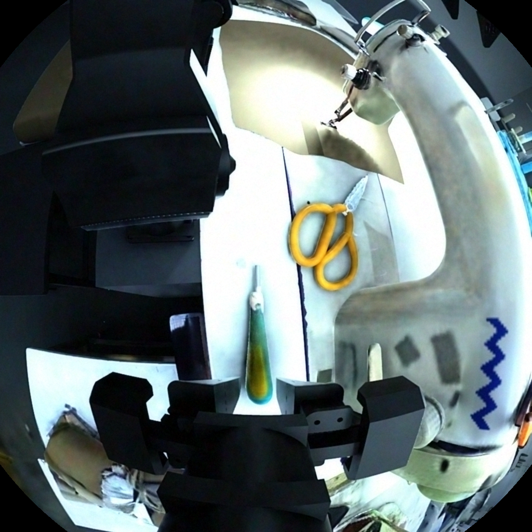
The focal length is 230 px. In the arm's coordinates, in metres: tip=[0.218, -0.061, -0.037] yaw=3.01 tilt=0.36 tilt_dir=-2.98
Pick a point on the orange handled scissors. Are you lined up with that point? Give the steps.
Orange handled scissors: at (328, 232)
Where the gripper would land: (253, 375)
Offset right in the image ≈ 0.090 m
Offset up in the image ≈ 0.148 m
Image right, in the arm's axes = (cos(yaw), sin(yaw)) = (cos(3.01), sin(3.01)) = (-0.991, 0.131)
Image up, in the arm's axes = (-sin(yaw), cos(yaw)) = (-0.131, -0.991)
Move = offset right * image right + offset up * image up = 0.090 * (-0.991, 0.131) + 0.148 * (-0.131, -0.991) = (-0.109, -0.135) m
Target = tip + move = (0.218, -0.061) + (-0.109, -0.135) = (0.109, -0.196) m
Distance to move = sqrt((-0.109)^2 + (-0.135)^2) = 0.174 m
Lined up (within 0.02 m)? 0.174 >= 0.02, so no
